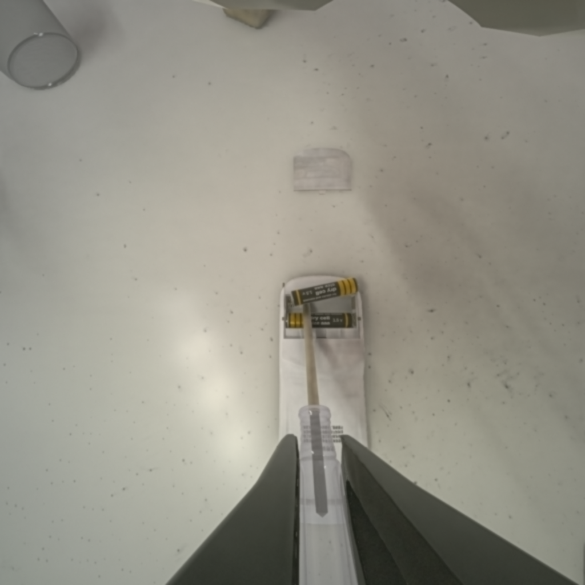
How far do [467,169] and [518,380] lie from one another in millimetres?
165

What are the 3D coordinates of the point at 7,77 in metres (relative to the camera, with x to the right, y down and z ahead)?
(-0.266, -0.201, 0.177)

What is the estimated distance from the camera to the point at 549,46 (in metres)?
0.178

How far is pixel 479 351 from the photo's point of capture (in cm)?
13.4

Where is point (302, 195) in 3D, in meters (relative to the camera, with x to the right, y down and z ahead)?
(0.008, -0.080, 0.155)

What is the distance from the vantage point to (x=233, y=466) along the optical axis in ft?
0.405

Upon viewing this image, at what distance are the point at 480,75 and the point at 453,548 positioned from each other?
0.314 m

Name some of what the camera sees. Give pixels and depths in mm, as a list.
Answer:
- rounded battery cover [315, 176]: 155 mm
- black battery [322, 323]: 121 mm

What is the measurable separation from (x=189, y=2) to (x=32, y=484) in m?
0.427

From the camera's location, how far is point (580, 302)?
139 mm

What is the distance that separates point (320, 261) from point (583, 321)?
0.193 metres

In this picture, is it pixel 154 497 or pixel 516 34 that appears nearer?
pixel 154 497

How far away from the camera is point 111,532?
0.388 feet

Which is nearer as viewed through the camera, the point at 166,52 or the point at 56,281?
the point at 56,281

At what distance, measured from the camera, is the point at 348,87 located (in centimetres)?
17.2

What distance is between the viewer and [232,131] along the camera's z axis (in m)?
0.166

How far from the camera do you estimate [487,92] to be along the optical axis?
170 mm
